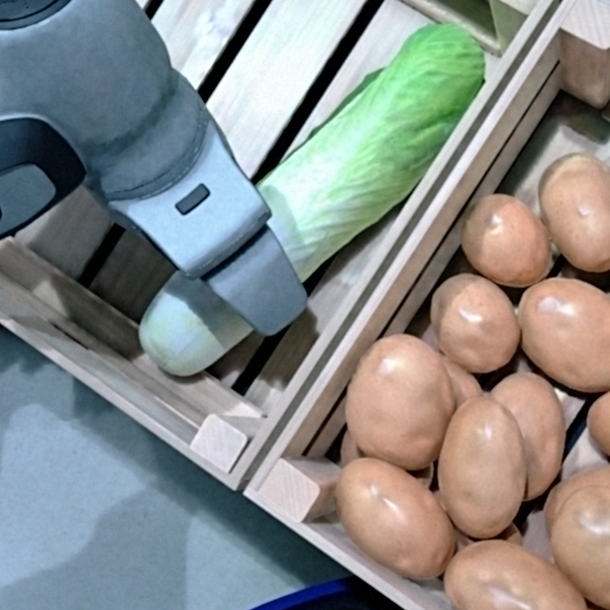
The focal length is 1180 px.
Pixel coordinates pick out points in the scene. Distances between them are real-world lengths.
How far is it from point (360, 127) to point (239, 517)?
56.4 centimetres

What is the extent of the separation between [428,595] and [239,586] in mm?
494

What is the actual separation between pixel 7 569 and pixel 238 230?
2.177 feet

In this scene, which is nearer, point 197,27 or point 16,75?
point 16,75

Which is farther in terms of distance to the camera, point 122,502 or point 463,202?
point 122,502

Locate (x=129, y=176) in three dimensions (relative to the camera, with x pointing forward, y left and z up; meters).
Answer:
(0.671, 0.099, 0.072)

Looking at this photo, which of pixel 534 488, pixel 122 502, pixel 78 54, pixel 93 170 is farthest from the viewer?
pixel 122 502

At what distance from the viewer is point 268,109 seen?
2.901 feet

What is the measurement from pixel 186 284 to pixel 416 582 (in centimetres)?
25.3

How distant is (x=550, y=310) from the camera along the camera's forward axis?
758mm

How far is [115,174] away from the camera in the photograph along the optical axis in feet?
2.20

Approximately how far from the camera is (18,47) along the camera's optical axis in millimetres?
584

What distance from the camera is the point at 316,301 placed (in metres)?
0.86

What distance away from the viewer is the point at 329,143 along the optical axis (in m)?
0.80

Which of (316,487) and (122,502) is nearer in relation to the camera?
(316,487)

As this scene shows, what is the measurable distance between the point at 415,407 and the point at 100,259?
330mm

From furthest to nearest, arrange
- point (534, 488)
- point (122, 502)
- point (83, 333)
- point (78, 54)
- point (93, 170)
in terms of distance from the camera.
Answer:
point (122, 502), point (83, 333), point (534, 488), point (93, 170), point (78, 54)

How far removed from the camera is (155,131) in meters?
0.66

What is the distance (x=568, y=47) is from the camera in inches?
28.58

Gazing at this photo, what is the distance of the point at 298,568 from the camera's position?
47.32 inches

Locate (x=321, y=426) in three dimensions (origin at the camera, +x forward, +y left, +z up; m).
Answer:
(0.773, -0.011, -0.080)

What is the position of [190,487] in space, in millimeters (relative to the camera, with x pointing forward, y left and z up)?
(1242, 121, -193)

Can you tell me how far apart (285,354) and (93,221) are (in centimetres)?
18.3
